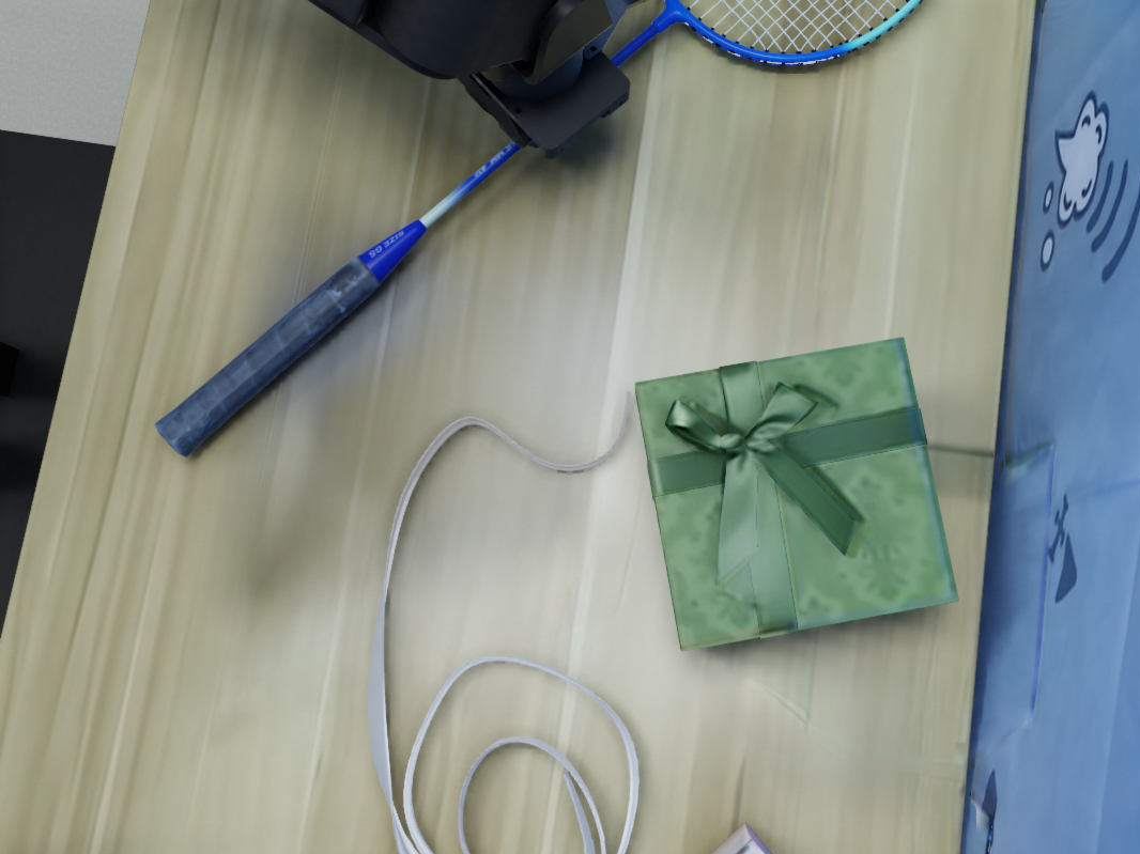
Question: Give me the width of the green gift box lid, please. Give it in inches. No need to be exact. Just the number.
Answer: 6

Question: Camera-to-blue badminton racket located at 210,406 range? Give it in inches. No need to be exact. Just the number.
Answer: 30

